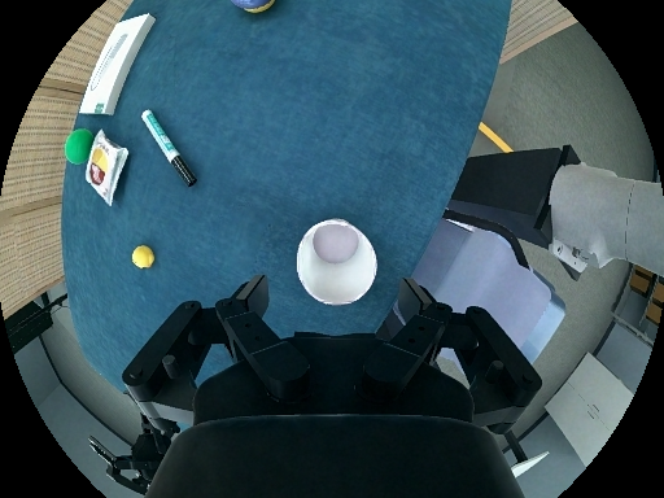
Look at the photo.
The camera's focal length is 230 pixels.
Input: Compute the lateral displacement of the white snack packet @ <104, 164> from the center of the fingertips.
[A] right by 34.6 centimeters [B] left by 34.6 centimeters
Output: B
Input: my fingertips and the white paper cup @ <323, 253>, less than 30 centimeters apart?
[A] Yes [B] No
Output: A
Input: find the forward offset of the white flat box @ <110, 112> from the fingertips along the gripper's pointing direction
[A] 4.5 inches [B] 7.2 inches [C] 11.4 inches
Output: A
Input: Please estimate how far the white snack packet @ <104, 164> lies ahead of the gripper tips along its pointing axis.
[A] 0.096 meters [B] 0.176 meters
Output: A
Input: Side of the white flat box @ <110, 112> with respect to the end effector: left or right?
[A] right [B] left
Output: B
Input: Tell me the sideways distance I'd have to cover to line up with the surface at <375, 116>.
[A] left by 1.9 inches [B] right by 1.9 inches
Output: B
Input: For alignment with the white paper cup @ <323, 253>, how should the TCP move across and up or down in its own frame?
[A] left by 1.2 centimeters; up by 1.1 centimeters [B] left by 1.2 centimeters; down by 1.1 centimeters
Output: B
